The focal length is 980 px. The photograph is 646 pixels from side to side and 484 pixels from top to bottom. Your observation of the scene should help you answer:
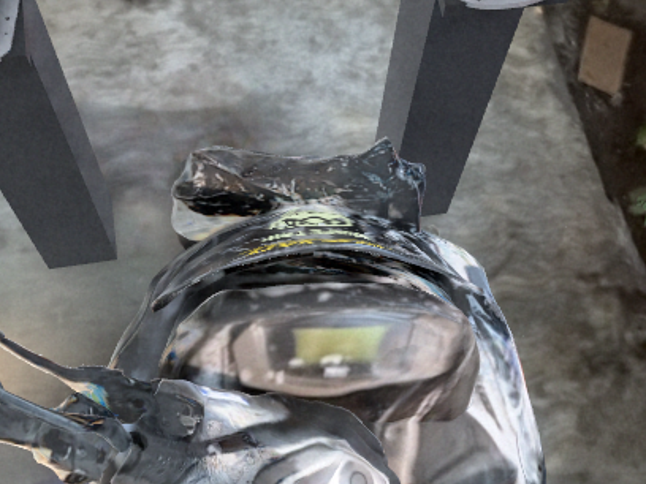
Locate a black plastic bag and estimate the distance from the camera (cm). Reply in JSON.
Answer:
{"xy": [225, 190], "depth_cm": 104.3}

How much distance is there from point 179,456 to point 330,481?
150 mm

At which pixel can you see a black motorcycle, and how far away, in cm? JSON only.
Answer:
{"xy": [398, 410], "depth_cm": 95.1}

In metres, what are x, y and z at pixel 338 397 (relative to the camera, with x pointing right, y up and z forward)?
(0.014, -0.150, 0.940)

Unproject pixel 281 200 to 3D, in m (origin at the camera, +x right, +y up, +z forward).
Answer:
(-0.045, 0.045, 1.054)

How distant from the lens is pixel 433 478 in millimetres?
956

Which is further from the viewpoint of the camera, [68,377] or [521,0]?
[521,0]

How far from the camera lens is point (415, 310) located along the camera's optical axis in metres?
0.878

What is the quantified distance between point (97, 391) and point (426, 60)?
86.2cm

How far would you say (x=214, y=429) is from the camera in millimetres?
835

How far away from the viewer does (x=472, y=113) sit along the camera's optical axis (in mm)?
1699

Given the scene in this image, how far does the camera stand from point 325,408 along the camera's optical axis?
935 mm

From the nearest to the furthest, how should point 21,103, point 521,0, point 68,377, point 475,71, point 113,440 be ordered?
point 113,440 → point 68,377 → point 521,0 → point 21,103 → point 475,71

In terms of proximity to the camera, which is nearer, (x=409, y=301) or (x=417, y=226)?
(x=409, y=301)

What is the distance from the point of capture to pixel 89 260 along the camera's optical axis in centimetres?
200.7

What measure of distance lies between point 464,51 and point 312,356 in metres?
0.759

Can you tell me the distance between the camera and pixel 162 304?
0.911 metres

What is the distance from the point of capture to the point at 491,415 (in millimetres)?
966

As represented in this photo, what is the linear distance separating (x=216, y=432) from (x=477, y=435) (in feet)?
0.892
